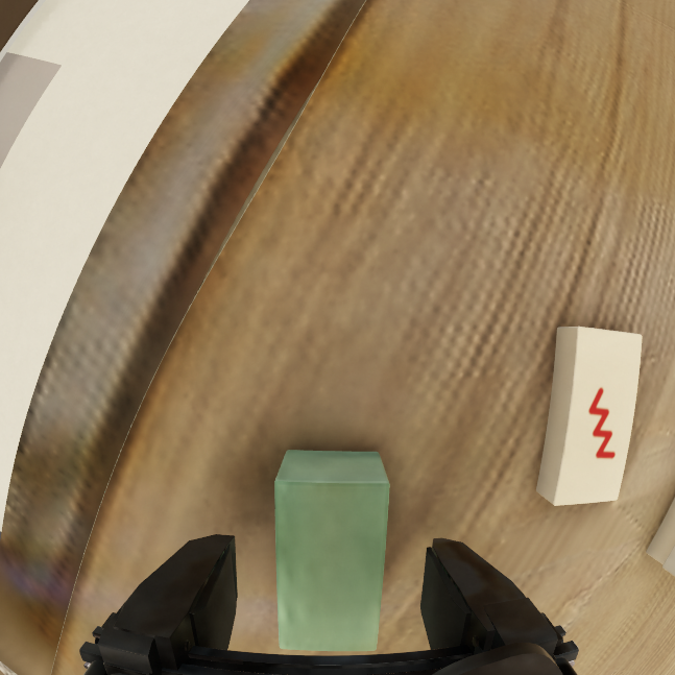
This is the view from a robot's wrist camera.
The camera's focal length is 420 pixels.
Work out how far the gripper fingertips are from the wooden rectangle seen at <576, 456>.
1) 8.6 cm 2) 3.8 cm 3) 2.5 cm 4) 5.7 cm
1
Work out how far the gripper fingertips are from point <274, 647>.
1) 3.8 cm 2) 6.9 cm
2
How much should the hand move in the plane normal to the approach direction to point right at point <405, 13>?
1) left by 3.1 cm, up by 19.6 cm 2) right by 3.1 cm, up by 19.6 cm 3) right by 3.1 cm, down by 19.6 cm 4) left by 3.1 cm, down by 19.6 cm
2
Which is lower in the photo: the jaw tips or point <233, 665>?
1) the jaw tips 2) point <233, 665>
2
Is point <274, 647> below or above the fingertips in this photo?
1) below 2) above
1
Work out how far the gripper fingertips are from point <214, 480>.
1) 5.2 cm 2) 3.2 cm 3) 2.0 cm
1
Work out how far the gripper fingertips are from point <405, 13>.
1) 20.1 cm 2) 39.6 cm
1
